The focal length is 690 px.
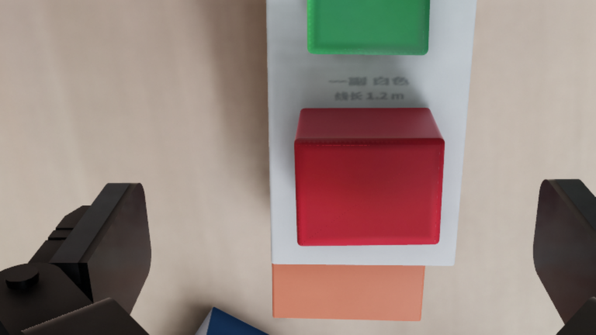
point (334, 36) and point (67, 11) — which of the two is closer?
point (334, 36)

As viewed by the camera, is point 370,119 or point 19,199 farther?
point 19,199

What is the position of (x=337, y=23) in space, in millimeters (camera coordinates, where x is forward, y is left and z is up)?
(158, -9, 33)

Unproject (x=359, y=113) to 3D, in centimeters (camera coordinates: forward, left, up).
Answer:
(19.8, -1.8, 1.6)

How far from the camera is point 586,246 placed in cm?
12.1

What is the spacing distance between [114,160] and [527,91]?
0.199 m

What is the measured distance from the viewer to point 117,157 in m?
0.336

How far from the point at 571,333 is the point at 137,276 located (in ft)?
0.298

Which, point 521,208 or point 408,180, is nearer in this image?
point 408,180

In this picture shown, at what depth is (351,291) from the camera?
0.865ft

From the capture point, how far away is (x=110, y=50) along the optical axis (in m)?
0.316

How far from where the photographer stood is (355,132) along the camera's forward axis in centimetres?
18.1

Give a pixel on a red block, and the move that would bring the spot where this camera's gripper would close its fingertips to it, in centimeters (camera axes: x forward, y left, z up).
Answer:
(389, 186), offset (2.3, -1.4, 0.4)

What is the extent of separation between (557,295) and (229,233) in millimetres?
232

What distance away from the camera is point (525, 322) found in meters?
0.368

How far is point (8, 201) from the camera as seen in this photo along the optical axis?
1.136 ft

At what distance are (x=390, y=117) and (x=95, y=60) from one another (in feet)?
0.577

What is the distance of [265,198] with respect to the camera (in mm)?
343
